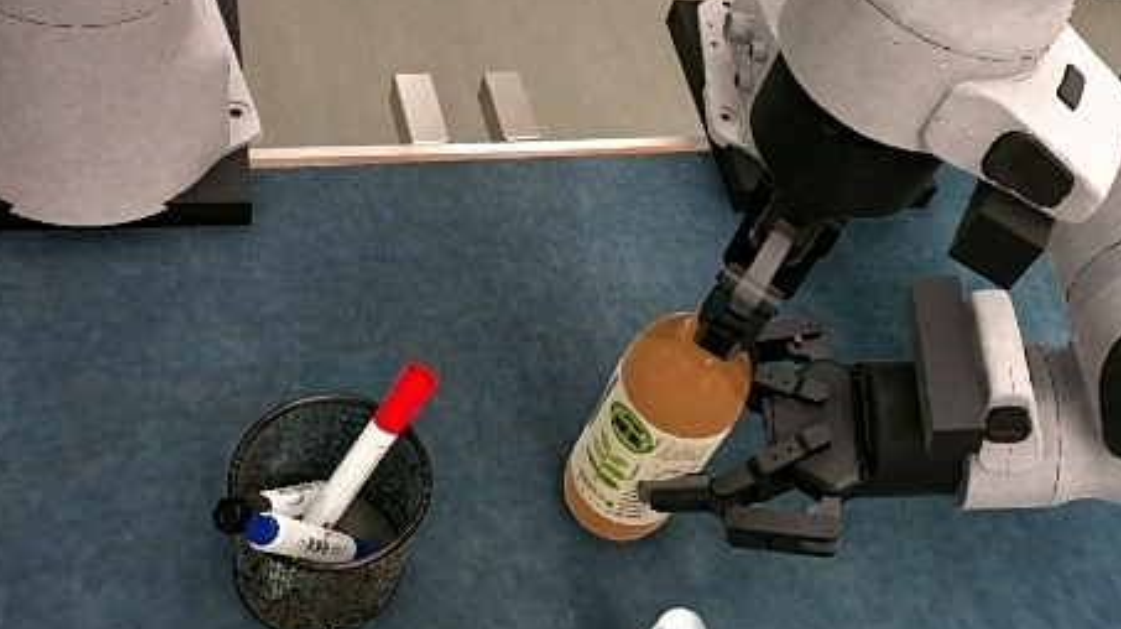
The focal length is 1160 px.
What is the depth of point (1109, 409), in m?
0.559
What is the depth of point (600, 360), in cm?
74.1
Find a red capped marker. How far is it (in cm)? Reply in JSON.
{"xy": [322, 513], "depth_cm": 55.9}
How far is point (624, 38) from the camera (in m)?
2.074
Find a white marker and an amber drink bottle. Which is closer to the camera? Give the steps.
White marker: at (280, 541), depth ≈ 47.6 cm
Amber drink bottle: at (637, 427), depth ≈ 57.7 cm
Compare the depths: 47.6 < 57.7
Closer to the camera: white marker
